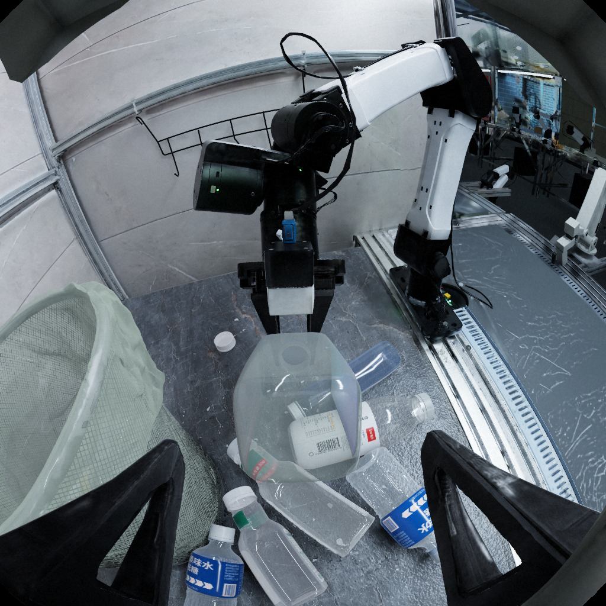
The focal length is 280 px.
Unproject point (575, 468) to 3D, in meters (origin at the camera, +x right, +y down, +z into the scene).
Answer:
(0.391, 0.237, 0.221)

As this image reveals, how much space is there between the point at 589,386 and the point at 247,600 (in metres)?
0.612

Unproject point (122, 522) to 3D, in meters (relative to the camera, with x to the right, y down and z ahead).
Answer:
(-0.045, 0.054, 0.045)

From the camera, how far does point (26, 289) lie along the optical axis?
1.318 ft

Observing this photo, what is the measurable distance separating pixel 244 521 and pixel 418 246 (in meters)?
0.441

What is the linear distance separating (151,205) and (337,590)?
0.833 metres

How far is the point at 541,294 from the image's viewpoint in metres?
0.481

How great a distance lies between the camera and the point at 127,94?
1.427 feet

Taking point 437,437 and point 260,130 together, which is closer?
point 437,437

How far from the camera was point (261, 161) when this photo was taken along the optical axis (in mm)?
235

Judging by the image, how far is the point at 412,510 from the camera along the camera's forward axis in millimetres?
222

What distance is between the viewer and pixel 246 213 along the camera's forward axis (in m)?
0.272

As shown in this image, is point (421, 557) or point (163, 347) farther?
point (163, 347)

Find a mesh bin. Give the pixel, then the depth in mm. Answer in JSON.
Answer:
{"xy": [219, 493], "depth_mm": 304}

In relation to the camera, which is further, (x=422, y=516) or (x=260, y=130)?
(x=260, y=130)

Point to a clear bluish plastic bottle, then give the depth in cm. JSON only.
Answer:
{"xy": [366, 371], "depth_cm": 38.7}

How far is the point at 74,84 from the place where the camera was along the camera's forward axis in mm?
369

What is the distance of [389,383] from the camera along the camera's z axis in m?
0.417

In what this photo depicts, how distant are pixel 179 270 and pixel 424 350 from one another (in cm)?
66.5
